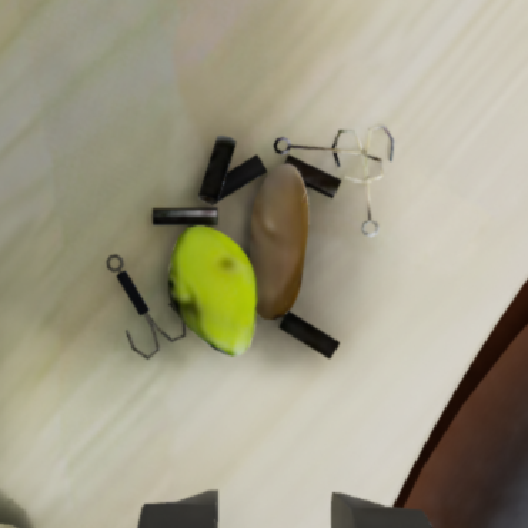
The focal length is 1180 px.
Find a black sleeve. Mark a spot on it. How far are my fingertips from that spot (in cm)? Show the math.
Where the fingertips would meet: at (274, 506), depth ≈ 23.1 cm
Black sleeve: at (290, 326), depth ≈ 29.8 cm
Ahead = object depth - fingertip depth = 29.8 - 23.1 = 6.7 cm
Right of the fingertips ≈ 0.7 cm
Down from the fingertips ≈ -3.6 cm
Distance = sqrt(ahead^2 + right^2 + down^2) = sqrt(6.7^2 + 0.7^2 + (-3.6)^2) = 7.6 cm
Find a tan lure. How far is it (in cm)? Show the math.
Location: (276, 214)
Opposite edges: (273, 319), (284, 164)
Apparent size = sqrt((284 - 273)^2 + (319 - 164)^2) = 155 px
True size ≈ 3.9 cm
Depth = focal length * true size / apparent size = 1180 * 3.9 / 155 = 29.7 cm
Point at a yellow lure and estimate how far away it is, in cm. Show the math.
Location: (214, 314)
Opposite edges: (213, 228), (213, 347)
Apparent size = 347 - 228 = 119 px
True size ≈ 3.0 cm
Depth = focal length * true size / apparent size = 1180 * 3.0 / 119 = 29.7 cm
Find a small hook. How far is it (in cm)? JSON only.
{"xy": [140, 306], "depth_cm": 29.9}
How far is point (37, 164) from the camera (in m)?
0.302
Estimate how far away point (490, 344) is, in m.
0.575
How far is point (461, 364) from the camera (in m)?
0.301
